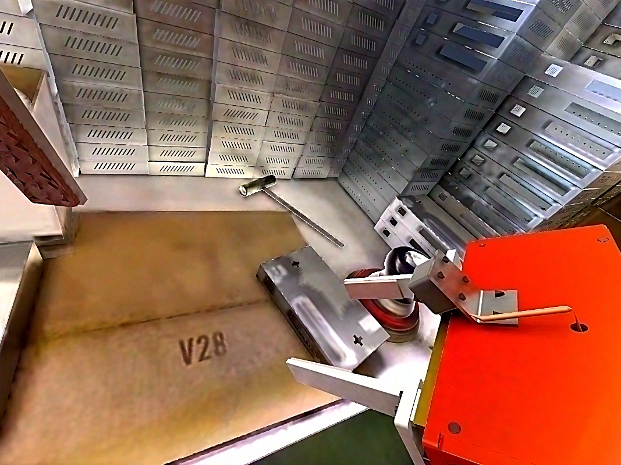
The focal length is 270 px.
The camera sees the point at column 313, row 176 at a depth of 624 millimeters.
The grey metal box @ column 598, row 90 has a depth from the camera of 437 millimeters.
From where the picture was taken, the point at column 339, row 24 is about 407 millimeters away.
Between the point at column 365, row 242 and the point at column 357, row 381, the one that comes first in depth is the point at column 357, row 381.
Of the point at column 559, row 244 and the point at column 313, row 179, the one in front from the camera's view is the point at column 559, row 244.
The 3D distance between the point at column 339, row 24 and the point at column 271, row 142 comes to 205 millimeters.
